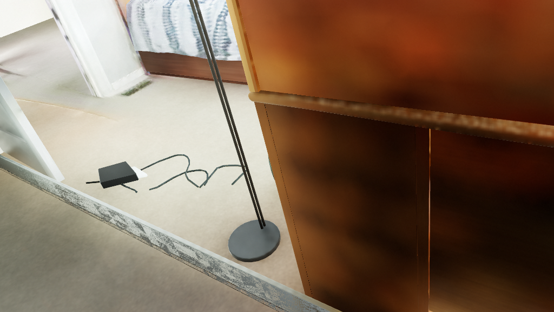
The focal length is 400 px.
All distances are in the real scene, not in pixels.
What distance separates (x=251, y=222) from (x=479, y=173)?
103.6 cm

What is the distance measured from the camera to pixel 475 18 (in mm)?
523

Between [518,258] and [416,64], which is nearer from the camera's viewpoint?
[416,64]

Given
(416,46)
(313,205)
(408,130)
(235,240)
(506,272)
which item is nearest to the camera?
(416,46)

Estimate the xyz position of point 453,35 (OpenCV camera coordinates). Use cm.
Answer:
(24.2, -16.5, 55.1)

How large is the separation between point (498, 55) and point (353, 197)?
1.350 feet

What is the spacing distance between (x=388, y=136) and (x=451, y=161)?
110mm

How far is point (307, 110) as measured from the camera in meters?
0.787

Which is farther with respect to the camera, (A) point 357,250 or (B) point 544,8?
(A) point 357,250

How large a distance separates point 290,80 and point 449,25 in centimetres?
30.7

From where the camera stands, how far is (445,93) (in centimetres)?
60.5

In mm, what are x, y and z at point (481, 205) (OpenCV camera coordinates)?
(344, 83, 678)

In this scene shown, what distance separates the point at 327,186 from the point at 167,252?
878 millimetres

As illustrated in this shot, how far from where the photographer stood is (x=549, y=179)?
1.919ft

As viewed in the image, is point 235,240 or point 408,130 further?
point 235,240

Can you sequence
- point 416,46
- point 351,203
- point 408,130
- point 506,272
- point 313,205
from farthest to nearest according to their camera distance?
point 313,205, point 351,203, point 506,272, point 408,130, point 416,46

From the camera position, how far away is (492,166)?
0.626m

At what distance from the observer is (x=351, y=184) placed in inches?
32.79

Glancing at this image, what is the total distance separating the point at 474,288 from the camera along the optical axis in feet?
2.613

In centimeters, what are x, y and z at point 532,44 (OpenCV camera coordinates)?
(31.9, -13.9, 50.3)

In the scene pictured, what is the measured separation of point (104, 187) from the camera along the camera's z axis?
6.619ft

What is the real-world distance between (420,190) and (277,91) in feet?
1.087

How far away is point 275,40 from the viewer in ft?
2.417
